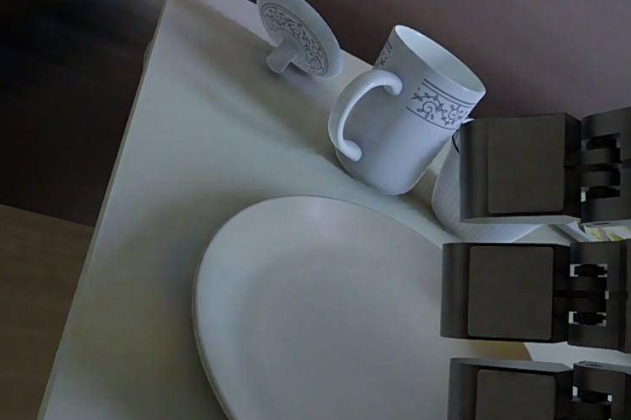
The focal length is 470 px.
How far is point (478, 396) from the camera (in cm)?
13.4
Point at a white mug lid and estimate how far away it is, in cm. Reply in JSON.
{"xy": [309, 38], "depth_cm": 40.3}
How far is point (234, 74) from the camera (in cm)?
38.7
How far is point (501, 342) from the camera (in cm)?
29.0
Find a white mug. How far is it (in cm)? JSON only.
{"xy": [391, 104], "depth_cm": 33.4}
